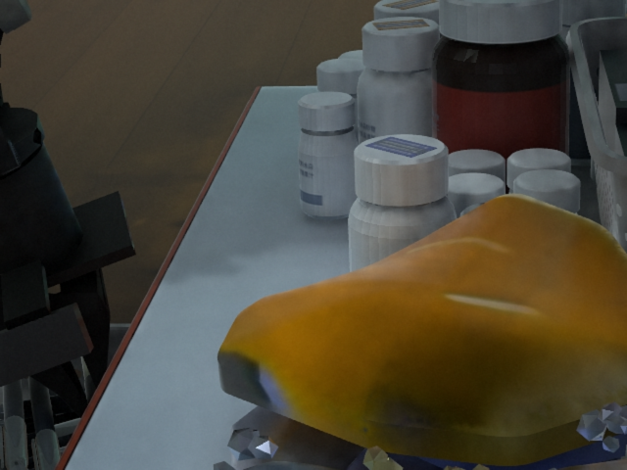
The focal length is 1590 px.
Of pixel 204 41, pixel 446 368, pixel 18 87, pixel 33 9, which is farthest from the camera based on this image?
pixel 33 9

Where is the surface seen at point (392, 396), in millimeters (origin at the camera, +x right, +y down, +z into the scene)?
(25, 51, 501)

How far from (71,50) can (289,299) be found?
55.17 inches

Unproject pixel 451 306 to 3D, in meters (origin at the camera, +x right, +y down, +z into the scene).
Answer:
(0.046, 0.024, 0.536)

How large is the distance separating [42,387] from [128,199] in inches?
21.99

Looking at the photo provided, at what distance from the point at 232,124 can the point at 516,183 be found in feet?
3.072

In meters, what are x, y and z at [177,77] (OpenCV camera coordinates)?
(-0.152, -0.176, 1.781)

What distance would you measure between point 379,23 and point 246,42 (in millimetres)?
1135

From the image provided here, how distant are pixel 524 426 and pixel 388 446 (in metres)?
0.043

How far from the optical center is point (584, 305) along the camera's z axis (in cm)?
54.7

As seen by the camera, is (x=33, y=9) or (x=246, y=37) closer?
(x=246, y=37)

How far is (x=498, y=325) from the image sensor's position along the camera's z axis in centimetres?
52.7

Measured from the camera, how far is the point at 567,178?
0.681 metres

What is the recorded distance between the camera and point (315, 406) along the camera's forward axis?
1.701ft

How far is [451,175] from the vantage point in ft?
2.365

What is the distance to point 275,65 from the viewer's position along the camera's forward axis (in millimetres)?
1817

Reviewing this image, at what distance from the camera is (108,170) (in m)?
1.472

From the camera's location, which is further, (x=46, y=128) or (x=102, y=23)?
(x=102, y=23)

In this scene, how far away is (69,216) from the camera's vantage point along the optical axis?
77.8 cm

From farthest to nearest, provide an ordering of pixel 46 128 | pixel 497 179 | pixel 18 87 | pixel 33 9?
pixel 33 9 > pixel 18 87 > pixel 46 128 > pixel 497 179

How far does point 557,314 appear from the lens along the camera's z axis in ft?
1.766

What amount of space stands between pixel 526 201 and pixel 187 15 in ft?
4.935

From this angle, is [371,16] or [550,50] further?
[371,16]
